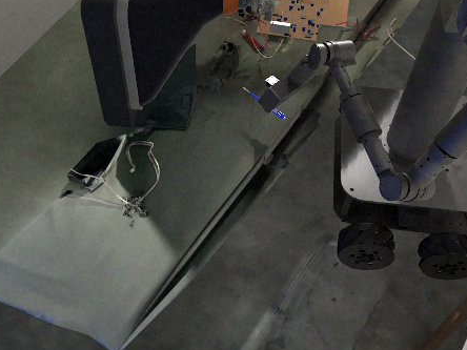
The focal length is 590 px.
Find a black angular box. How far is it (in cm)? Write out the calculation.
Pixel: (90, 163)
Endpoints: (80, 183), (125, 134)
Apparent size = √((125 − 80)² + (183 − 134)²) = 67 px
Physical size ≈ 19.2 cm
Distance from the camera = focal length × physical size ÷ apparent size = 590 × 19.2 ÷ 67 = 169.1 cm
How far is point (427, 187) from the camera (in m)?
1.29
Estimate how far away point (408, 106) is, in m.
1.75
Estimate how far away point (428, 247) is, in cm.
188.0
